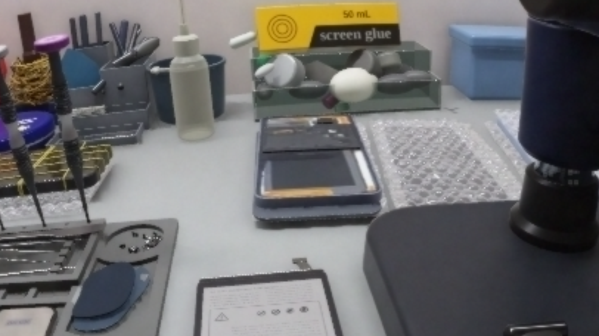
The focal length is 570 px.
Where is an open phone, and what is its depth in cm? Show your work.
Location: (301, 177)
Opposite edges: (256, 163), (369, 158)
Apparent size = √((369 − 256)² + (163 − 158)²) = 113 px
Actual size ≈ 7.8 cm
Distance from the camera = focal length × actual size ÷ apparent size = 570 × 7.8 ÷ 113 = 39.3 cm
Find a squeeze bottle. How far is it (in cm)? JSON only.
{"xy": [191, 68], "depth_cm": 44.5}
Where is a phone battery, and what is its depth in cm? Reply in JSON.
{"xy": [276, 326], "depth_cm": 24.7}
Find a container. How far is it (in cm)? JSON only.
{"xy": [371, 53], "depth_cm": 49.8}
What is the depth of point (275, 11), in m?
0.492
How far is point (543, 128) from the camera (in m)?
0.226
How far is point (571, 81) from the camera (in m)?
0.206
